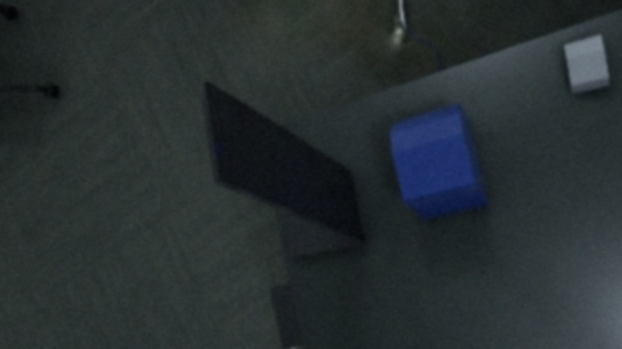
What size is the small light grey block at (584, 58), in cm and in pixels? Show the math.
Physical span ≈ 6.5 cm
Opposite edges: (581, 40), (591, 89)
Apparent span = sqrt((591 - 581)^2 + (89 - 40)^2) = 50 px
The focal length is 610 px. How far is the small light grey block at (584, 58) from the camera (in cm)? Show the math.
Distance from the camera = focal length * physical span / apparent span = 610 * 6.5 / 50 = 79.3 cm
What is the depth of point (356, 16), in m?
1.803
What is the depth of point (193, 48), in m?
2.025
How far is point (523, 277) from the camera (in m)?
0.805
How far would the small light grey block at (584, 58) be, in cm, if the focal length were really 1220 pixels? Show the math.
Distance from the camera = focal length * physical span / apparent span = 1220 * 6.5 / 50 = 158.6 cm
